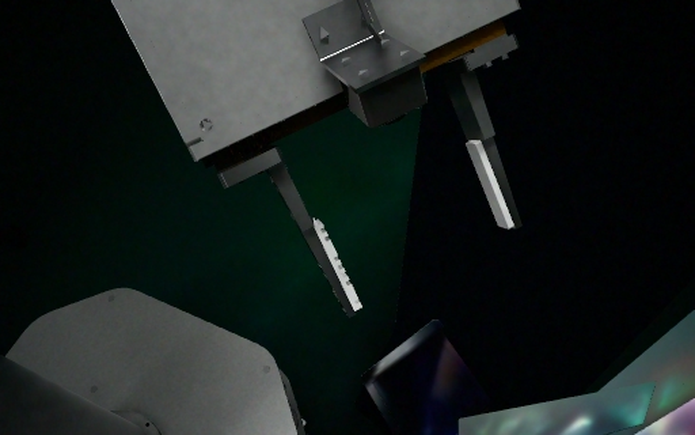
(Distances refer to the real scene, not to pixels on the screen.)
The distance of the spot at pixel (103, 328) from the spot at pixel (368, 42) is about one hundred one centimetres.
In camera coordinates, the spot at pixel (357, 42) has a depth of twenty-two centimetres.
The direct distance between the spot at pixel (236, 265) and the spot at pixel (240, 297) works out to nine centimetres.
Along the camera's viewing axis, the spot at pixel (103, 328) is one hundred seven centimetres out.
Judging by eye, the spot at pixel (240, 297) is one hundred forty-eight centimetres from the camera.
Judging by eye, the spot at pixel (384, 257) is one hundred fifty centimetres from the camera.
The spot at pixel (411, 267) sits one hundred forty-seven centimetres from the camera.
Between the spot at pixel (236, 265) and the spot at pixel (368, 42), the lens is nearest to the spot at pixel (368, 42).
